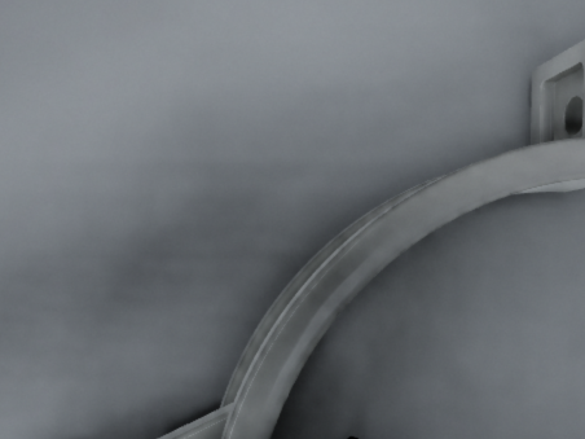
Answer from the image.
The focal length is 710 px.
the point at x=34, y=405 z distance from camera (centimeters) = 11
distance from the point at x=34, y=405 to the point at x=440, y=93 (centimeters) = 9
estimated depth of the point at x=440, y=93 (centimeters) = 12
distance from camera to the point at x=409, y=158 (centimeters) = 12
the point at x=83, y=354 z distance from camera (centimeters) = 11
3D dist the point at x=409, y=158 to the point at x=83, y=354 (centimeters) = 6
the point at x=546, y=136 distance from lens (centimeters) = 12
depth of the point at x=334, y=167 (centimeters) = 12
